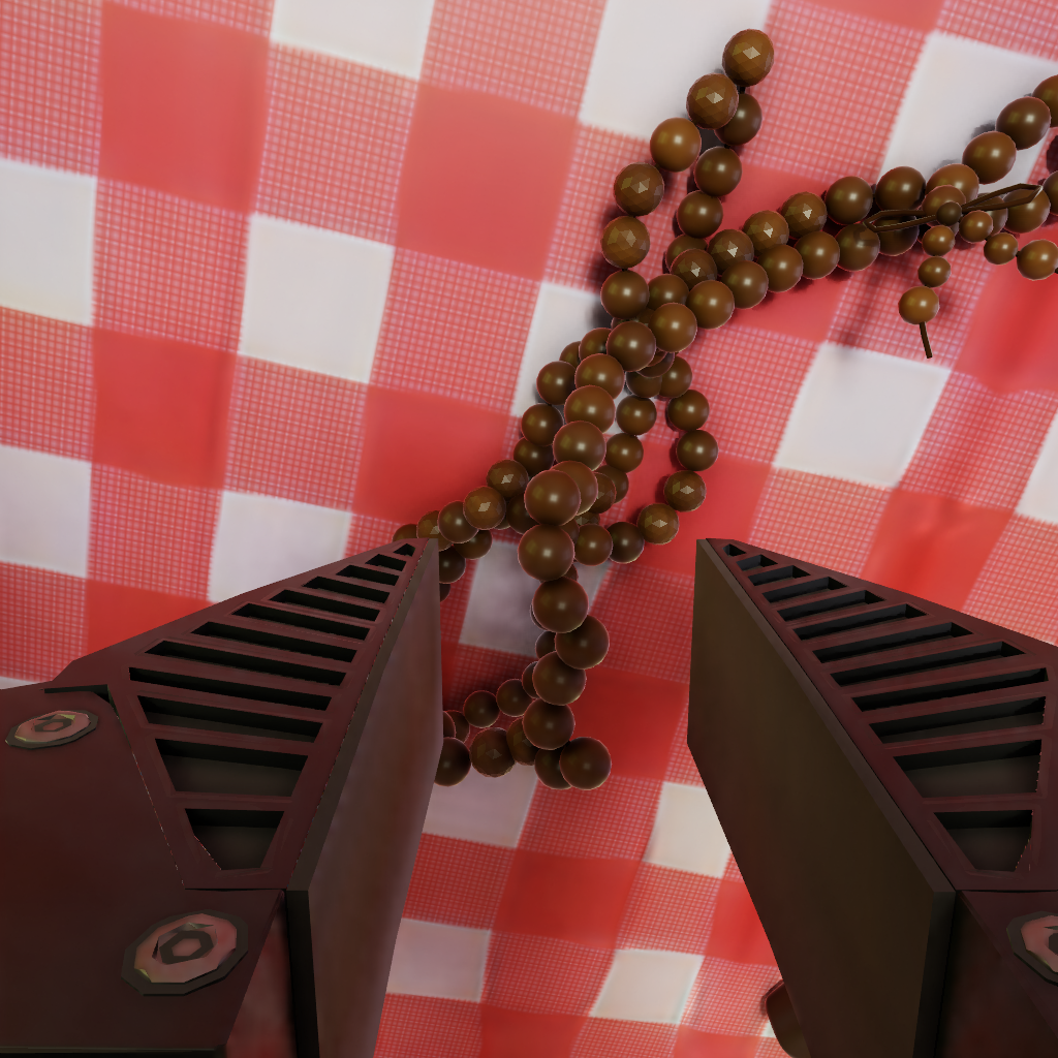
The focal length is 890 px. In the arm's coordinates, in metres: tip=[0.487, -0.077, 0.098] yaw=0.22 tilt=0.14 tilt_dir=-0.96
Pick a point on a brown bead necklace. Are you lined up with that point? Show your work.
Brown bead necklace: pixel (663, 314)
Spot straight below the gripper: (558, 601)
Error right in the picture: about 0.020 m
Error up in the picture: about 0.033 m
Picture right, in the arm's axes = (cos(yaw), sin(yaw)) = (cos(0.22), sin(0.22)) = (0.976, 0.218)
Picture up, in the arm's axes = (-sin(yaw), cos(yaw)) = (-0.218, 0.976)
Move = error right * picture right + error up * picture up = 0.020 * (0.976, 0.218) + 0.033 * (-0.218, 0.976) = (0.012, 0.037) m
Goal = tip + move = (0.487, -0.077) + (0.012, 0.037) = (0.499, -0.040) m
Distance to move = sqrt(0.012^2 + 0.037^2) = 0.039 m
Lined up (within 0.02 m)? 0.039 >= 0.02, so no
